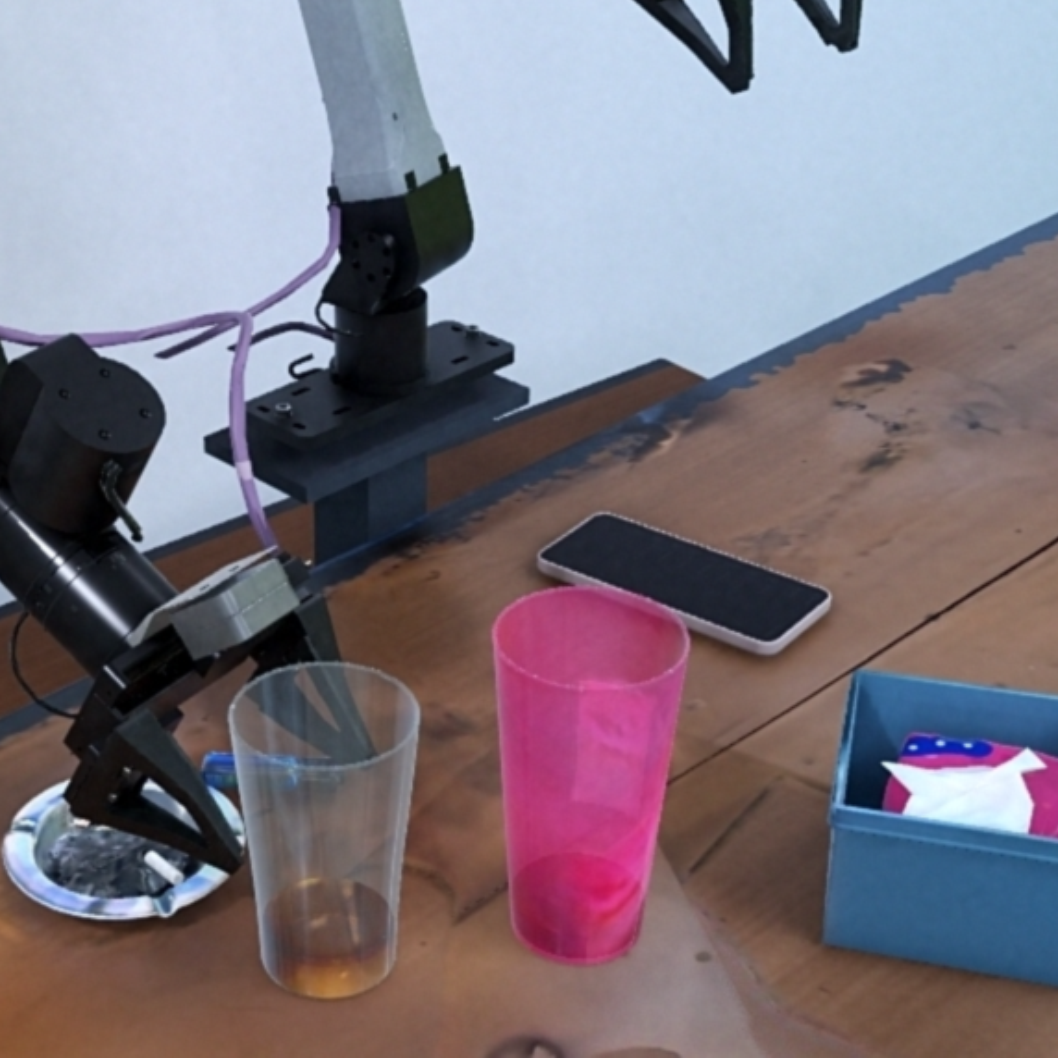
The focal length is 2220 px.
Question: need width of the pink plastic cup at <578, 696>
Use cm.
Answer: It measures about 7.3 centimetres.

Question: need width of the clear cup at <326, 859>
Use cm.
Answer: It measures about 7.1 centimetres.

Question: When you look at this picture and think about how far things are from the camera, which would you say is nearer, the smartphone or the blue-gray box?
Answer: The blue-gray box is nearer the lens.

